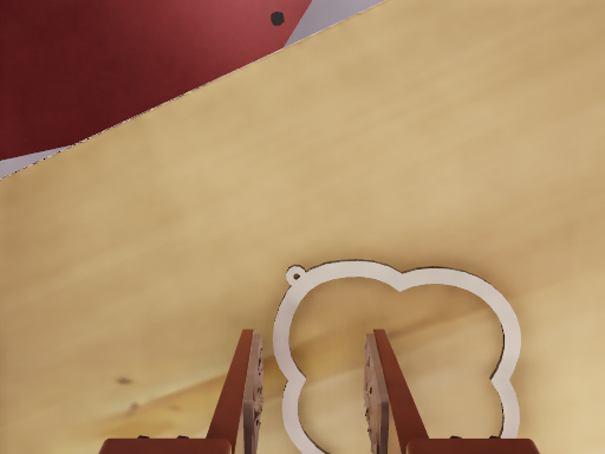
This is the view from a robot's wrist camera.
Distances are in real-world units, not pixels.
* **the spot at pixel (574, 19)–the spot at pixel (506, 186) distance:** 5 cm
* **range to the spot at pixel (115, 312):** 22 cm
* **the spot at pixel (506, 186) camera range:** 21 cm
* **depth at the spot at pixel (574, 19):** 20 cm
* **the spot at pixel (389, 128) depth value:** 21 cm
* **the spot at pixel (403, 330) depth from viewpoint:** 22 cm
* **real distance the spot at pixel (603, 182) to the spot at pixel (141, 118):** 14 cm
